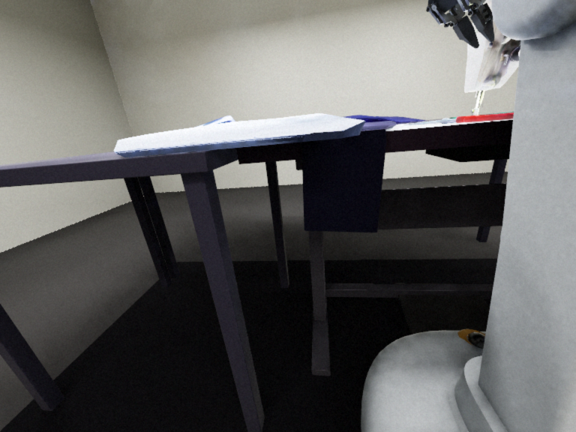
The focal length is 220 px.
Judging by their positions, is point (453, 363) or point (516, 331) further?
point (453, 363)

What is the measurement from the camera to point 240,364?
1.698 feet

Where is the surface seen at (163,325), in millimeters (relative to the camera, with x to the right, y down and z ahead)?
(-558, 488, 1005)

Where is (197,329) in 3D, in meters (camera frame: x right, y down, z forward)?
(-0.387, 0.487, 0.963)

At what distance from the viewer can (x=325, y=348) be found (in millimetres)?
798

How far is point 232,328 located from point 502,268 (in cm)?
47.5

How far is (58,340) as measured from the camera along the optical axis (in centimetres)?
97.9

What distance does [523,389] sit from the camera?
28.1 cm

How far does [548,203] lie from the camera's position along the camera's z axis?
0.24m

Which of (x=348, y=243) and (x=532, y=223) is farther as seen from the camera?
(x=348, y=243)

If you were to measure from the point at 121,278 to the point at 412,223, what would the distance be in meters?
1.63

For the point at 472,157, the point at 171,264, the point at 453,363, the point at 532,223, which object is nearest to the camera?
the point at 532,223

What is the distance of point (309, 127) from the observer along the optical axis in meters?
0.33

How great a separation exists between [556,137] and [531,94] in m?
0.06

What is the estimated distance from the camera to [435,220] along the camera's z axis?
2.421ft

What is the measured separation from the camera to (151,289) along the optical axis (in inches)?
49.42

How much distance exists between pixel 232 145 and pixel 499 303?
440 millimetres

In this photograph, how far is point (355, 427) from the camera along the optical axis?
60.5cm

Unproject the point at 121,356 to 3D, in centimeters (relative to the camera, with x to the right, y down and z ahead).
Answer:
(-64.6, 54.6, 87.3)

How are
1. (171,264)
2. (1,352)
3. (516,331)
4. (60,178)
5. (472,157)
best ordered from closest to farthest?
1. (516,331)
2. (60,178)
3. (472,157)
4. (1,352)
5. (171,264)

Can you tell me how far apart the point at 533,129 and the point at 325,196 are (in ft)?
0.94

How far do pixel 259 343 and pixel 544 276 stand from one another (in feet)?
2.79
